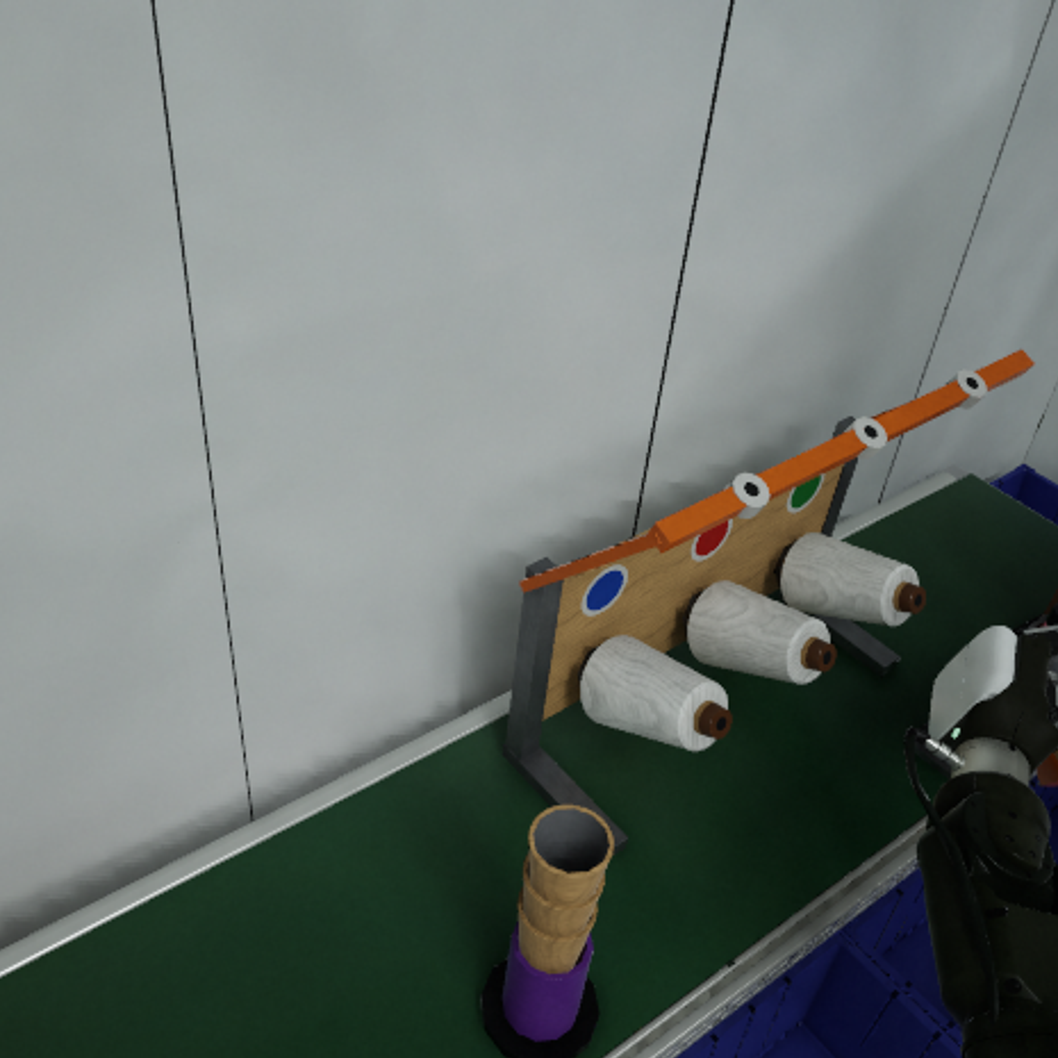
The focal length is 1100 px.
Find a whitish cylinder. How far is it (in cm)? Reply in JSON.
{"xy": [858, 579], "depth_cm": 97.5}
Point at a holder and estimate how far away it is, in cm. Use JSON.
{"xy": [517, 997], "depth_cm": 75.9}
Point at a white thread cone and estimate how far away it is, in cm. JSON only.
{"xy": [676, 704], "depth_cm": 83.5}
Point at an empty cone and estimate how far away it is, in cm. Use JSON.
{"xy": [563, 961], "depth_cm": 72.0}
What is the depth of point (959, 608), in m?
1.180
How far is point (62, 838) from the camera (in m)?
0.910
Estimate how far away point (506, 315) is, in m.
0.842
